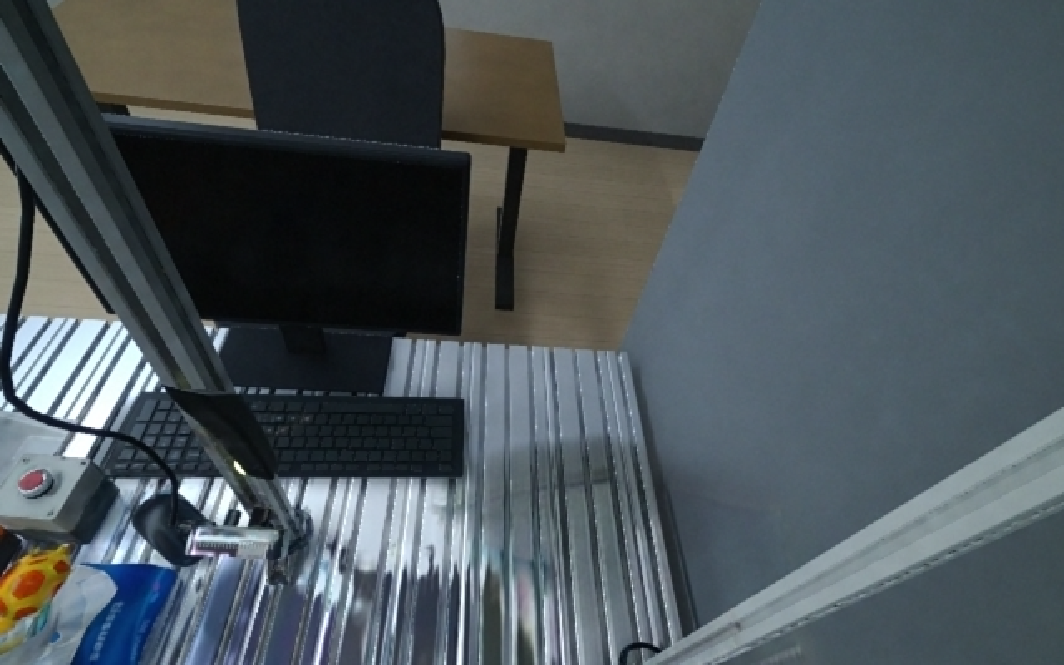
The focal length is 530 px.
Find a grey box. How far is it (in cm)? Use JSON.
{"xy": [54, 492], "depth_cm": 60.1}
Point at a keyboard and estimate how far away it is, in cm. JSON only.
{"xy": [323, 421], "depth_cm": 77.1}
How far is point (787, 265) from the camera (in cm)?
54.5
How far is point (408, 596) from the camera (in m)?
0.67
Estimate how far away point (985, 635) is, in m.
0.33
